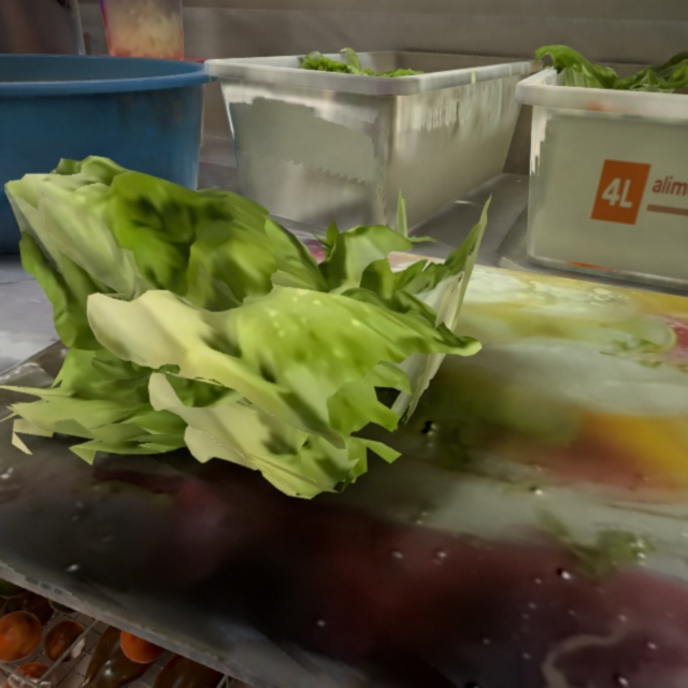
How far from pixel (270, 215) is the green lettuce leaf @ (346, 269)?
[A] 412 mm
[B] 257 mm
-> B
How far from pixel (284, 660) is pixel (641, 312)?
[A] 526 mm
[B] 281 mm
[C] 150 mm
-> B
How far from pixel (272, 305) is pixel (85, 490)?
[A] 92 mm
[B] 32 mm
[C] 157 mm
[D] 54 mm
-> A
